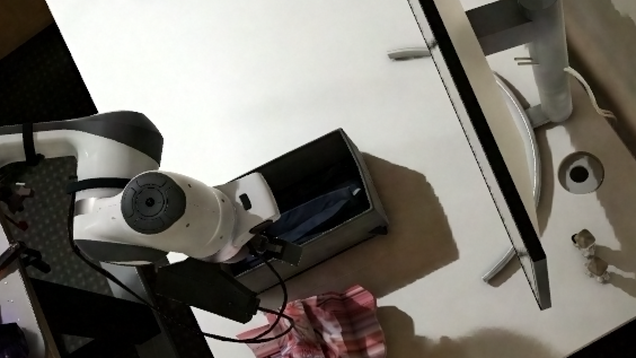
Q1. how far away is the surface at <540, 134> from the monitor located at <467, 70>
1: 2.13 metres 2: 0.54 metres 3: 1.35 metres 4: 0.85 metres
A1. 2

Q2. Looking at this photo, what's the depth of the surface at <91, 350>?
1: 3.74 metres 2: 2.33 metres
A2. 2

Q3. Which has the larger distance to the camera, the surface at <540, 134> or the monitor located at <467, 70>?
1: the surface at <540, 134> 2: the monitor located at <467, 70>
A3. 1

Q4. How far apart are the surface at <91, 350> and the surface at <275, 165> in real space, point to point?
1: 2.28 metres 2: 1.12 metres
A4. 2

Q5. Camera distance of the surface at <621, 162>?
1: 0.76 metres 2: 0.41 metres 3: 1.41 metres
A5. 3

Q6. Give me the direct distance from the surface at <93, 83> to the surface at <493, 47>.
1: 0.43 metres 2: 0.11 metres 3: 0.87 metres 4: 0.21 metres
A6. 3

